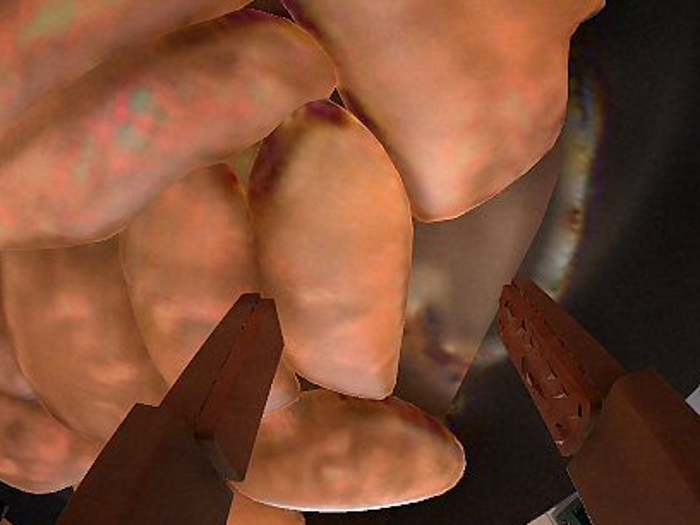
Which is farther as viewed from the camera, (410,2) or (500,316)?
(500,316)

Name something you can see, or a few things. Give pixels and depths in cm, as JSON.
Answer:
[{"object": "chicken wing", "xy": [323, 170], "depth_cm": 5.3}]

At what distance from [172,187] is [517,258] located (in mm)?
81

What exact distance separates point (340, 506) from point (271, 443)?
3.6cm

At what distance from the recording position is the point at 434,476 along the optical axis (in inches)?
3.66

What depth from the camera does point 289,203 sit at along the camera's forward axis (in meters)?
0.057

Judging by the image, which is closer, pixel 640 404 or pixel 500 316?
pixel 640 404

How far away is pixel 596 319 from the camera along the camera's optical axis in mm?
79

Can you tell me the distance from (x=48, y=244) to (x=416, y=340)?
0.097 metres

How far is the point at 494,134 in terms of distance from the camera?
0.050 meters

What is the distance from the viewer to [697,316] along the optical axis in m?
0.055

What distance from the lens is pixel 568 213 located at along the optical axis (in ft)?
0.226

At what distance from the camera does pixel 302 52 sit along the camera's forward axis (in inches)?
1.69

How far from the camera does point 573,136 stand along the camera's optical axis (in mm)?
57

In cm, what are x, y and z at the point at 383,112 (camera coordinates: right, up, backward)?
(0.5, 2.5, -5.1)

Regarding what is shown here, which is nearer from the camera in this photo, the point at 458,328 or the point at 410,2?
the point at 410,2

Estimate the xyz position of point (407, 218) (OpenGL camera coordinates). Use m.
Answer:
(0.011, 0.008, -0.063)

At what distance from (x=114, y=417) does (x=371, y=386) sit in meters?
0.074
